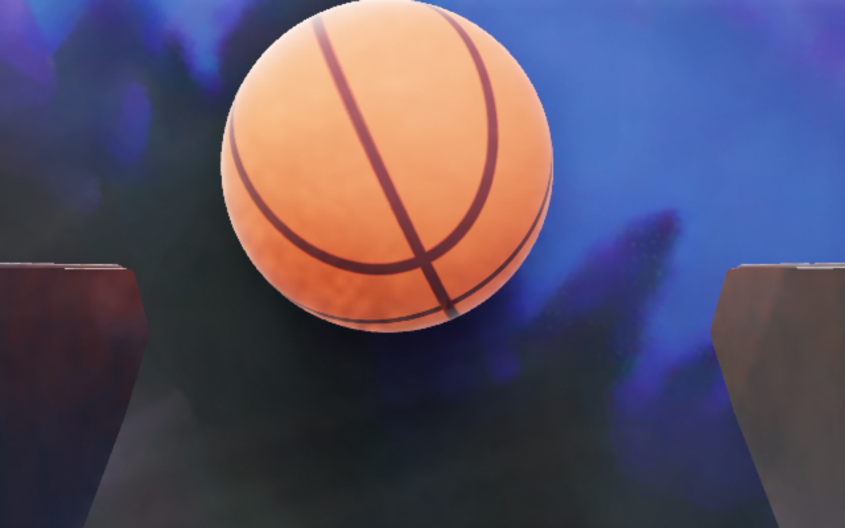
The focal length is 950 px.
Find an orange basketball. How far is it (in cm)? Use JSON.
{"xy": [353, 205], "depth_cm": 15.0}
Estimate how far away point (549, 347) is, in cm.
21.0
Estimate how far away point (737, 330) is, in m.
0.115
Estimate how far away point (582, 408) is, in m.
0.210
